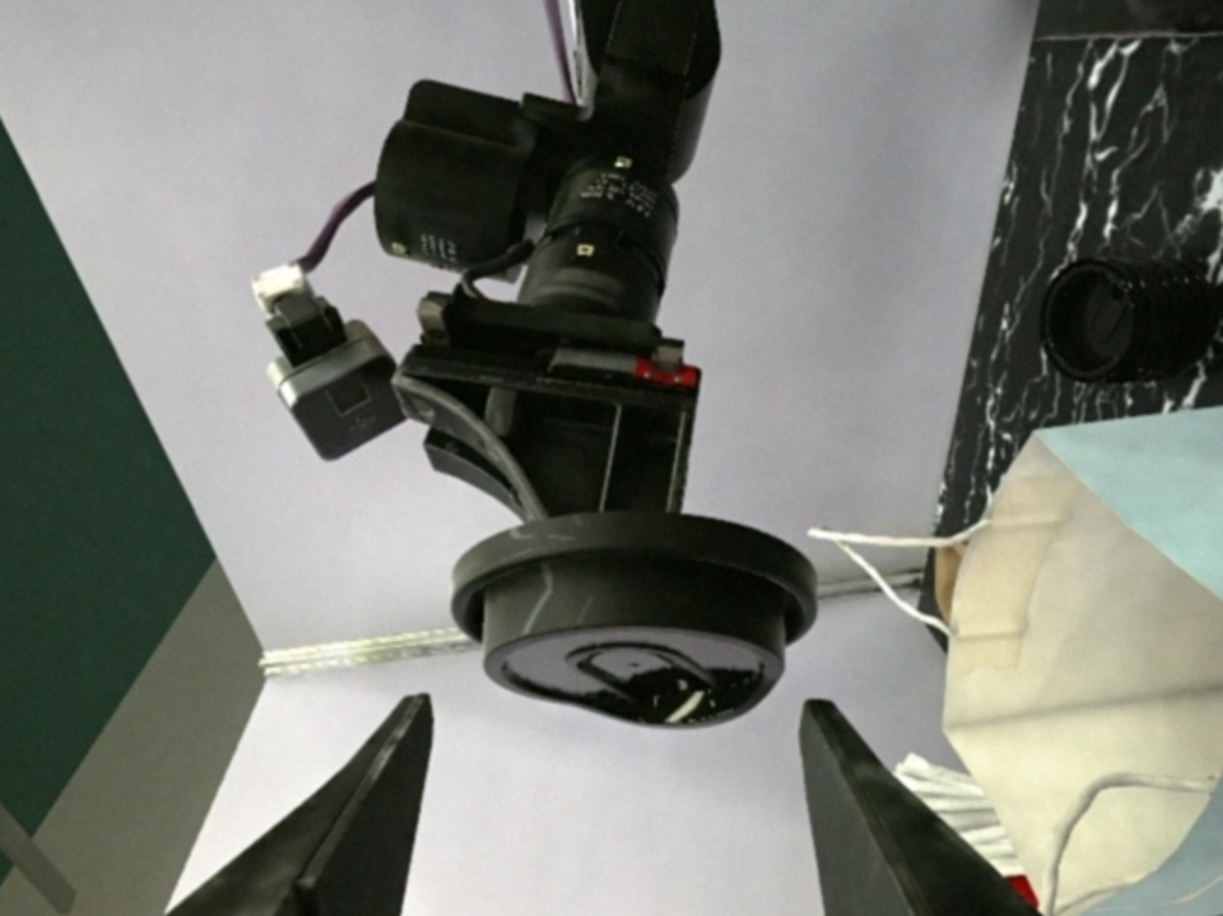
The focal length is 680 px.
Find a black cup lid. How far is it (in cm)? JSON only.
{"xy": [662, 638], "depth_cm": 14.6}
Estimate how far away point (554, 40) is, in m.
0.331
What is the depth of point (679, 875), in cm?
70.0
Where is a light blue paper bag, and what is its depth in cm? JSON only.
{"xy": [1113, 690], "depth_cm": 40.6}
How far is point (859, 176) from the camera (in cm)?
73.0
